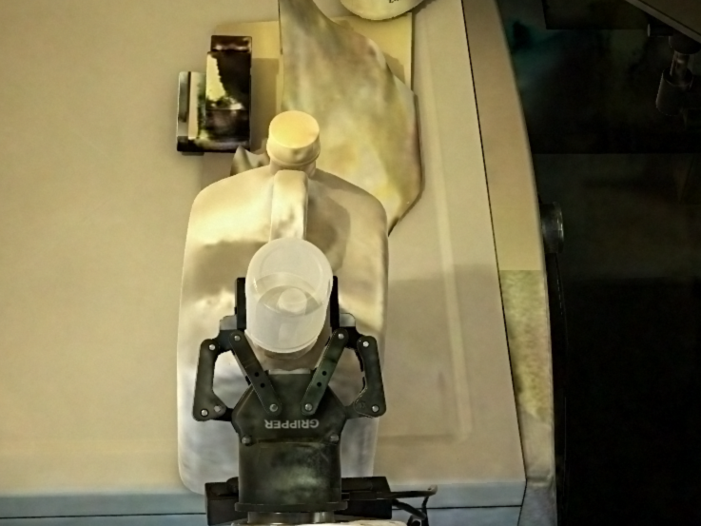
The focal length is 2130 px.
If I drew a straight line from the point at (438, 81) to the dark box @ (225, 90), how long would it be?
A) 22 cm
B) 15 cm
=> A
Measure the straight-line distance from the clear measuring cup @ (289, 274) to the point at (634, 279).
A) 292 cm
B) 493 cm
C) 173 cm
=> C
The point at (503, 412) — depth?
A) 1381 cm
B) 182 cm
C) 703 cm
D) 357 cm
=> B
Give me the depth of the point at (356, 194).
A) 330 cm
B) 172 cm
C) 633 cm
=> B
